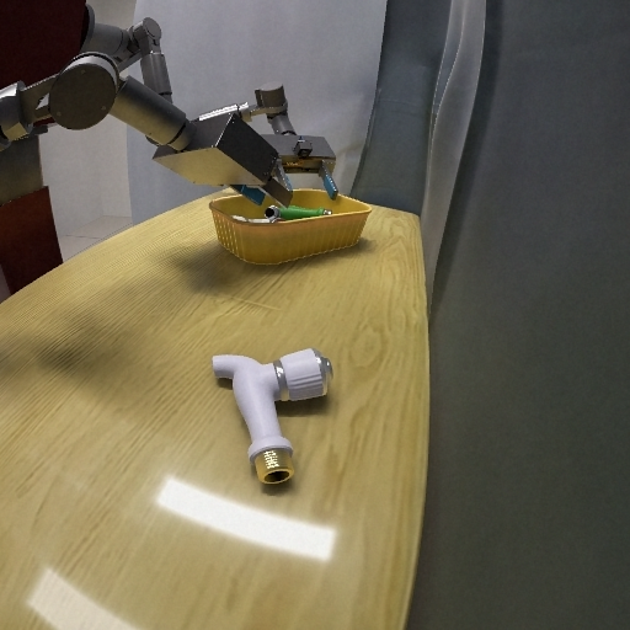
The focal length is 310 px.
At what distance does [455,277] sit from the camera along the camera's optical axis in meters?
0.252

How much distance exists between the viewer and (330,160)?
543mm

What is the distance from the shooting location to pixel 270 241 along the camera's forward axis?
370mm

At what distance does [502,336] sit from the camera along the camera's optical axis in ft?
0.462

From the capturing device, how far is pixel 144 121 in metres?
0.231

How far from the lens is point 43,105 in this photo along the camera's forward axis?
0.402 feet

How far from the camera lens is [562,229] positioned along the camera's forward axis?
99 mm

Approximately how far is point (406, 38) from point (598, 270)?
81.0 centimetres

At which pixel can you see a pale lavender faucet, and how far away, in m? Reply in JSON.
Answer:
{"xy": [249, 380], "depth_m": 0.198}

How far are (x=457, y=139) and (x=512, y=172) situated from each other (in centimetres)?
23.3

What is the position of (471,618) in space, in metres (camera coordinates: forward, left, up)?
(0.065, -0.059, -0.114)

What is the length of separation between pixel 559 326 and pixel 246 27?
95.3cm

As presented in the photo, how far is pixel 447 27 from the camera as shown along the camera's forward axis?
0.458 m

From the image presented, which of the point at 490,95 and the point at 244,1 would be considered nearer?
the point at 490,95

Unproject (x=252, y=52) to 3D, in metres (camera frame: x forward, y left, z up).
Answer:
(0.607, 0.166, 0.701)

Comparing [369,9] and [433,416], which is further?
[369,9]

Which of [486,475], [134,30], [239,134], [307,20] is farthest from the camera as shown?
[307,20]

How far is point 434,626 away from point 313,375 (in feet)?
0.549
